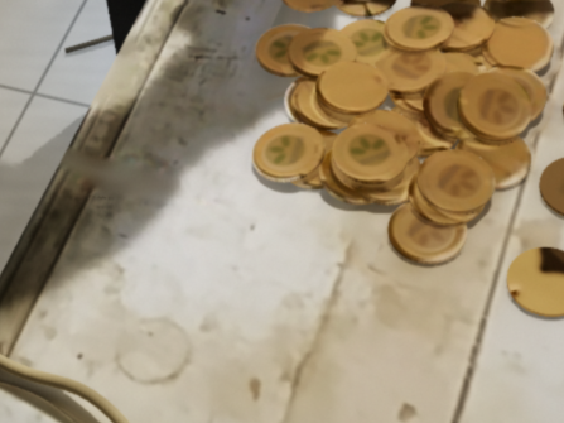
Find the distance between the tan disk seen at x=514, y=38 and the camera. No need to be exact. approximately 43 inches
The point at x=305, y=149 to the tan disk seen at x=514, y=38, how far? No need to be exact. approximately 8 inches
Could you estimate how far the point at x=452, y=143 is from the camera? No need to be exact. approximately 41 inches
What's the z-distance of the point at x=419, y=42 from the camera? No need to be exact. approximately 43 inches
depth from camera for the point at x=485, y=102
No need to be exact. approximately 41 inches
